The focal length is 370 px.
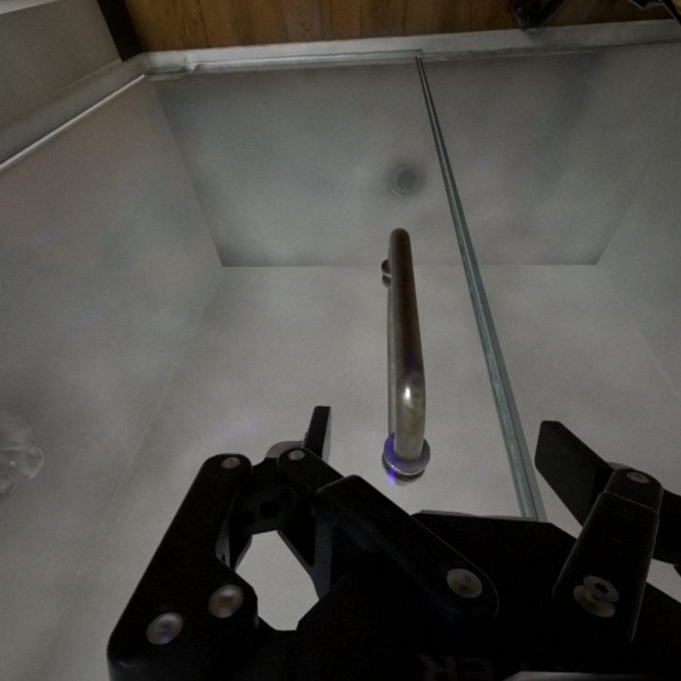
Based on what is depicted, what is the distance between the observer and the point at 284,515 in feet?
0.360

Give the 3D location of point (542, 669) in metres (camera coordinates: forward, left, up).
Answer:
(0.059, -0.032, -0.052)

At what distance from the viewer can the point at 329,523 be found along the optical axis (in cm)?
8.9

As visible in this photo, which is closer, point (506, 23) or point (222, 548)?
point (222, 548)

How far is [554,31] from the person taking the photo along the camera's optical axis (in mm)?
929

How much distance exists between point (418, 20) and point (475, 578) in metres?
1.246

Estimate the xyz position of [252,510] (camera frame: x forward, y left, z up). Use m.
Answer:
(0.106, 0.025, -0.049)

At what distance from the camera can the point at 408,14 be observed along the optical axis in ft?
3.067

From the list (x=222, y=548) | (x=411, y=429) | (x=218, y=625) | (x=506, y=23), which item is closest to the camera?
(x=218, y=625)

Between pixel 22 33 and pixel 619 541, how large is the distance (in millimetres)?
1103

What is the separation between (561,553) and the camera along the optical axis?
0.082 m

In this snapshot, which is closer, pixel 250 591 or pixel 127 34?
pixel 250 591

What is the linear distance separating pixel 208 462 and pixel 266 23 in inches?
48.92

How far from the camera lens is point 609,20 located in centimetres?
91.2

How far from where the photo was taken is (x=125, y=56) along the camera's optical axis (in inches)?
38.23

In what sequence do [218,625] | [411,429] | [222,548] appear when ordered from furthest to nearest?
[411,429] > [222,548] > [218,625]

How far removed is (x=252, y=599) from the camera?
6.6cm

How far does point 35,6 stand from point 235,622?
3.702 feet

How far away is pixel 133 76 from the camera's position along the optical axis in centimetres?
101.2

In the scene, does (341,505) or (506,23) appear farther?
(506,23)

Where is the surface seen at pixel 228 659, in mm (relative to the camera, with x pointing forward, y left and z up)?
(62, 18, -53)

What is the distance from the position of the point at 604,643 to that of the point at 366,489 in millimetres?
49
